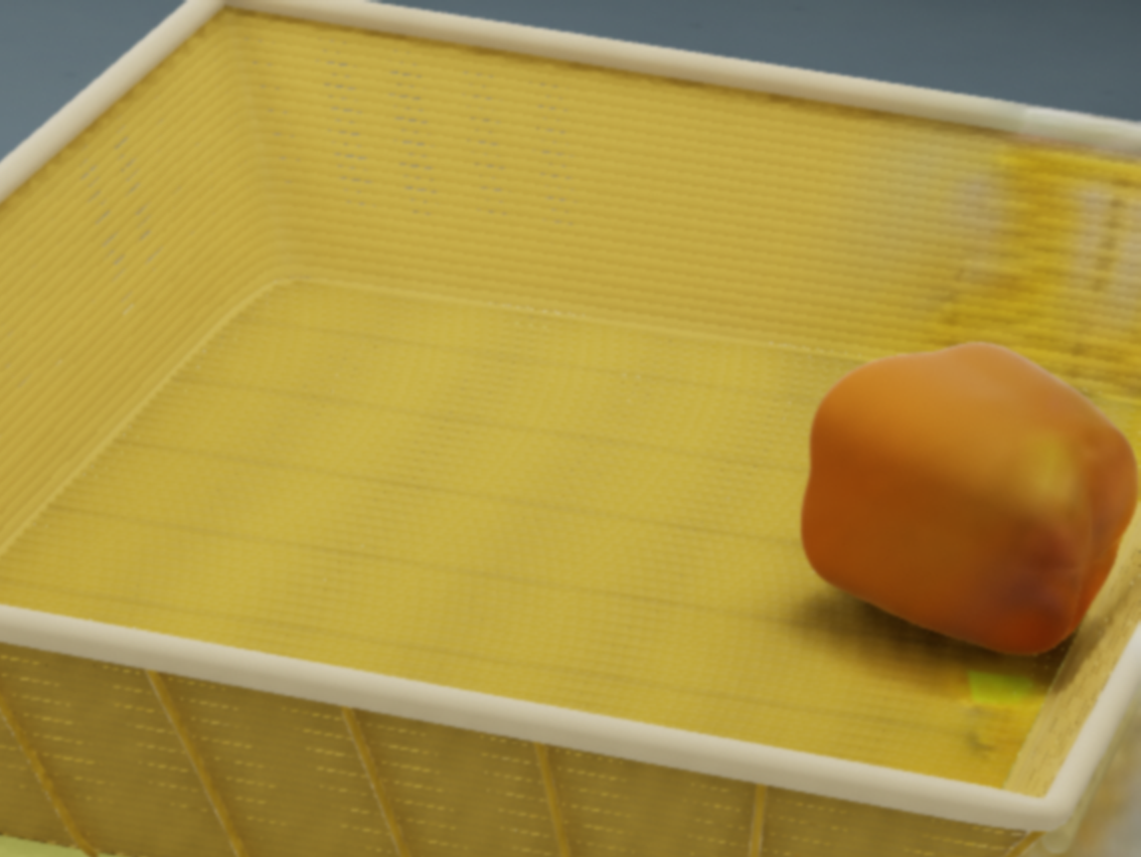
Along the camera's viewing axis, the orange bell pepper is 4 feet out.
